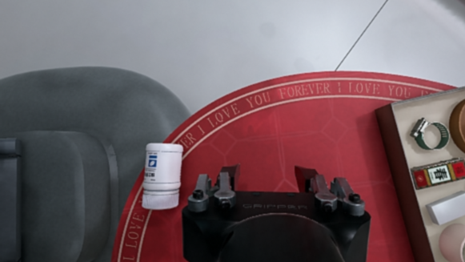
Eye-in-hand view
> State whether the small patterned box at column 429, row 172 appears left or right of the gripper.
right
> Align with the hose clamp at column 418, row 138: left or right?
right
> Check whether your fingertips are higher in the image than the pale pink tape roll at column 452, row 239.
yes
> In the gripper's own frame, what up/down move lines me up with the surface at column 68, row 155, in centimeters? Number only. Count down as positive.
2.4
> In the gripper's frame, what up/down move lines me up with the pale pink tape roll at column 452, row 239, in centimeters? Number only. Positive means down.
9.1
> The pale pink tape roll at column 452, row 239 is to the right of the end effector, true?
yes
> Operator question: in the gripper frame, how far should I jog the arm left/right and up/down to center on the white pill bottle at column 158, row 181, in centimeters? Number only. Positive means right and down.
-11.7, 2.2
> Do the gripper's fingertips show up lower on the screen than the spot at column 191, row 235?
no
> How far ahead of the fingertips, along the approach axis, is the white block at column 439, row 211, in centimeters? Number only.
3.5
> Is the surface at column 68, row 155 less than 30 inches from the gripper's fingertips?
yes
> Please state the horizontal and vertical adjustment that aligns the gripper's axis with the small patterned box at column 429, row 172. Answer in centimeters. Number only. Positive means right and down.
19.3, 2.0
